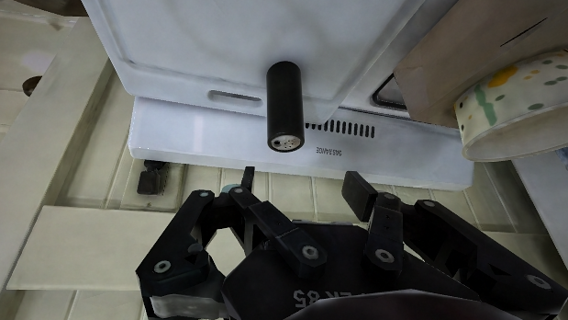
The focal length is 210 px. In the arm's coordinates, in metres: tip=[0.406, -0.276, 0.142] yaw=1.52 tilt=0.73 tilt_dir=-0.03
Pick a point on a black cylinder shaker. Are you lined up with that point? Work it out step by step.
Black cylinder shaker: pixel (278, 96)
Where the gripper would land if lowered straight down: (290, 59)
Error right in the image: about -0.014 m
Error up in the image: about -0.005 m
Image right, in the arm's axes = (cos(yaw), sin(yaw)) = (cos(1.52), sin(1.52)) = (0.051, 0.999)
Image up, in the arm's axes = (-sin(yaw), cos(yaw)) = (-0.999, 0.051)
Move = error right * image right + error up * image up = -0.014 * (0.051, 0.999) + (-0.005) * (-0.999, 0.051) = (0.004, -0.014) m
Goal = tip + move = (0.406, -0.276) + (0.004, -0.014) = (0.410, -0.290) m
Distance to move = sqrt(0.004^2 + (-0.014)^2) = 0.015 m
Lined up (within 0.02 m)? 0.015 < 0.02, so yes
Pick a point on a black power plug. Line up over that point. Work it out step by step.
Black power plug: pixel (150, 176)
Where the gripper would land if lowered straight down: (290, 59)
Error right in the image: about -0.191 m
Error up in the image: about -0.128 m
Image right, in the arm's axes = (cos(yaw), sin(yaw)) = (cos(1.52), sin(1.52)) = (0.051, 0.999)
Image up, in the arm's axes = (-sin(yaw), cos(yaw)) = (-0.999, 0.051)
Move = error right * image right + error up * image up = -0.191 * (0.051, 0.999) + (-0.128) * (-0.999, 0.051) = (0.118, -0.197) m
Goal = tip + move = (0.406, -0.276) + (0.118, -0.197) = (0.524, -0.473) m
Distance to move = sqrt(0.118^2 + (-0.197)^2) = 0.230 m
Lined up already (within 0.02 m)? 0.230 >= 0.02, so no
